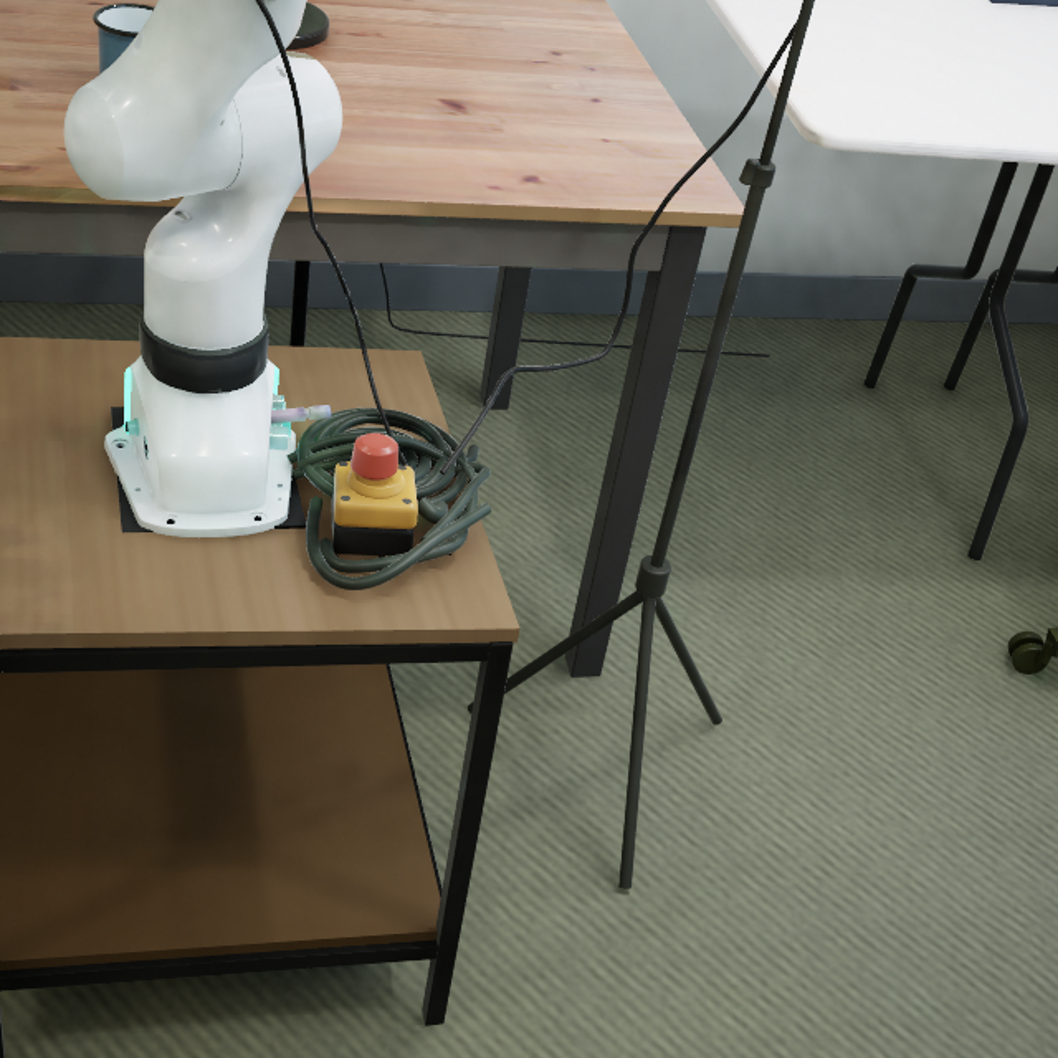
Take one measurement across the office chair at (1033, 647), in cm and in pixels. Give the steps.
Real span ≈ 6.3 cm
Endpoints: (1031, 631), (1037, 672)
Span in pixels = √((1037 − 1031)² + (672 − 631)²) = 41 px
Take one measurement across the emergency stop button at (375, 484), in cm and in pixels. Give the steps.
Real span ≈ 11.3 cm
Endpoints: (375, 433), (375, 555)
Span in pixels = 555 − 433 = 122 px
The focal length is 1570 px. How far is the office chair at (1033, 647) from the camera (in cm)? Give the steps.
Depth = focal length × real span / span in pixels = 1570 × 6.3 / 41 = 241.2 cm
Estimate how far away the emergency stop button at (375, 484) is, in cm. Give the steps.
Depth = focal length × real span / span in pixels = 1570 × 11.3 / 122 = 145.4 cm
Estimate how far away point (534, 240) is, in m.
1.784
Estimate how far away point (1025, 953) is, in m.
1.963
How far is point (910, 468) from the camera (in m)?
2.805
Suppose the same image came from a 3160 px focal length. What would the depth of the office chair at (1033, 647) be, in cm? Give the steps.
Depth = focal length × real span / span in pixels = 3160 × 6.3 / 41 = 485.6 cm
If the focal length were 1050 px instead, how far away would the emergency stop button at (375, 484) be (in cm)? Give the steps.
Depth = focal length × real span / span in pixels = 1050 × 11.3 / 122 = 97.3 cm
